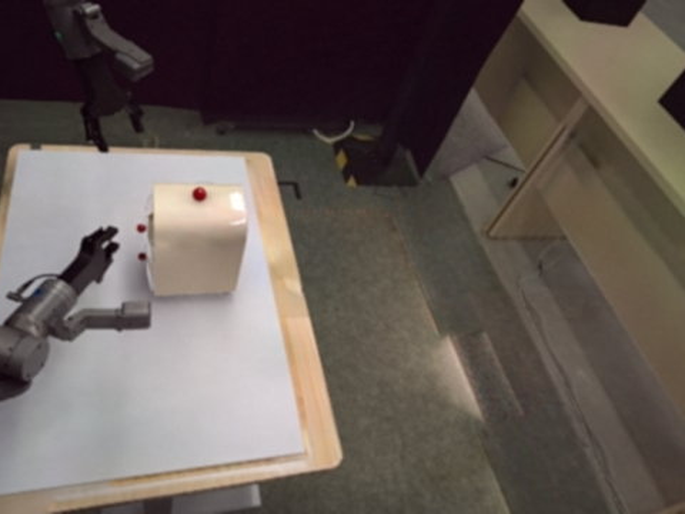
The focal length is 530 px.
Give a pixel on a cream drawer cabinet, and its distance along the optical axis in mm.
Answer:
[200, 222], 865 mm

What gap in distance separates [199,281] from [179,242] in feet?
0.401

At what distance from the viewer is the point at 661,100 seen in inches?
75.34

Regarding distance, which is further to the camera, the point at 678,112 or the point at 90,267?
the point at 678,112

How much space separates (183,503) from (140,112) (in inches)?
39.96

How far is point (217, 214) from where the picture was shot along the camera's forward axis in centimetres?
87.6

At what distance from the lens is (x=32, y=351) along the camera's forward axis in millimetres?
658

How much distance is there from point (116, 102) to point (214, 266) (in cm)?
31.9

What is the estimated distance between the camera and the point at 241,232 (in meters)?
0.892

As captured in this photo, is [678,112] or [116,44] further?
[678,112]

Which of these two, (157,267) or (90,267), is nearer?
(90,267)

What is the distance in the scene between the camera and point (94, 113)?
32.33 inches

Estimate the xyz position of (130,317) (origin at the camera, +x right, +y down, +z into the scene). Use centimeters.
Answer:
(-30.9, 8.8, 75.4)

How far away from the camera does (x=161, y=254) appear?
2.876 feet

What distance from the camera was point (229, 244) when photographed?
0.900 meters

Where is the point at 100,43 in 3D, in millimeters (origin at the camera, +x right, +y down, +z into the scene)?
(-351, -309, 747)

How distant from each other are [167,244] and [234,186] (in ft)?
0.520

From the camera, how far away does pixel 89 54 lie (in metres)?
0.783
